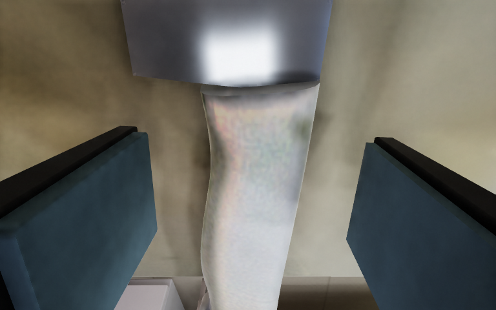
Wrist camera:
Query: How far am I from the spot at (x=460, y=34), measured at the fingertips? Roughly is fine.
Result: 6 centimetres.
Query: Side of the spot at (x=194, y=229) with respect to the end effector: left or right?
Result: Left.
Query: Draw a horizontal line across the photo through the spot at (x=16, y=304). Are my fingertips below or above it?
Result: Above.
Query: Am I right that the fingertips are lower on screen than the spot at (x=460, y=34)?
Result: Yes.
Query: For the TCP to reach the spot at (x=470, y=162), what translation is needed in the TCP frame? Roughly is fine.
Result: 7 centimetres right, 0 centimetres up and 2 centimetres forward.
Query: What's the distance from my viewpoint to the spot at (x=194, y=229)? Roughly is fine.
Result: 10 centimetres.
